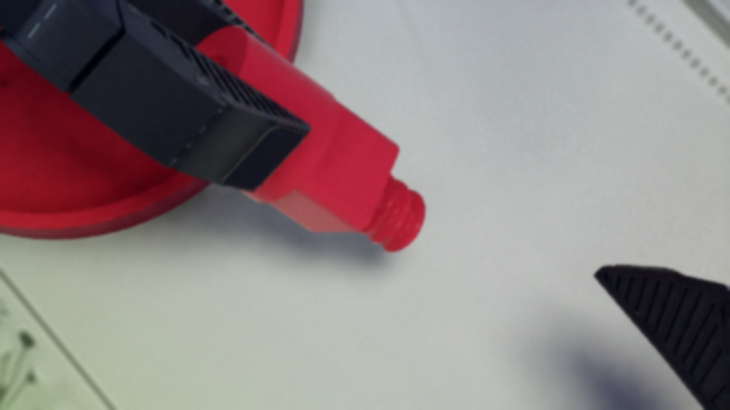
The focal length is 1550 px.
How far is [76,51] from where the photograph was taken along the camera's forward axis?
41.5cm

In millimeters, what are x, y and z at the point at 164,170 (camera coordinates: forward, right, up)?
(619, -80, 14)

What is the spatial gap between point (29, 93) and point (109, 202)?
0.058 metres

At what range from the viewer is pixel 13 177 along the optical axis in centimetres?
62.3

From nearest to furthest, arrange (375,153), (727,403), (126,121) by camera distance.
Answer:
(727,403), (126,121), (375,153)

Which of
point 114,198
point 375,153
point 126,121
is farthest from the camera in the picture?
point 114,198

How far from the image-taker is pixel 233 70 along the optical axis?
0.467m

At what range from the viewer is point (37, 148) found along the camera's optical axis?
625 mm

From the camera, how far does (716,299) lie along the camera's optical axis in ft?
1.328

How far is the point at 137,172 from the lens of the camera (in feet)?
2.032

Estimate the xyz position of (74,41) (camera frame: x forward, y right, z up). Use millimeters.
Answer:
(414, -77, 44)

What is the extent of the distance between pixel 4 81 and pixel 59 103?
0.025 metres

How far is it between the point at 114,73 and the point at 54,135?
21.6 cm

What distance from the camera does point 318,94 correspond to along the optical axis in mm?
485

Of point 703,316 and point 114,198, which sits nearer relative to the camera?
point 703,316

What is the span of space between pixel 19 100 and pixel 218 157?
211mm

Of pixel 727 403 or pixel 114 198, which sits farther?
pixel 114 198

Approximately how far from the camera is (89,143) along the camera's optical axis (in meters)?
0.624

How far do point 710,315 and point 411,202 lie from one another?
14.0 cm

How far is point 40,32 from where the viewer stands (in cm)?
41.2

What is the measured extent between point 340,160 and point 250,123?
5.5 cm

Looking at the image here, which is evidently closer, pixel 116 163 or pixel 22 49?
pixel 22 49

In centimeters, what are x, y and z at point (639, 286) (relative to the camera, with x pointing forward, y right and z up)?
(42.5, 7.5, -2.2)
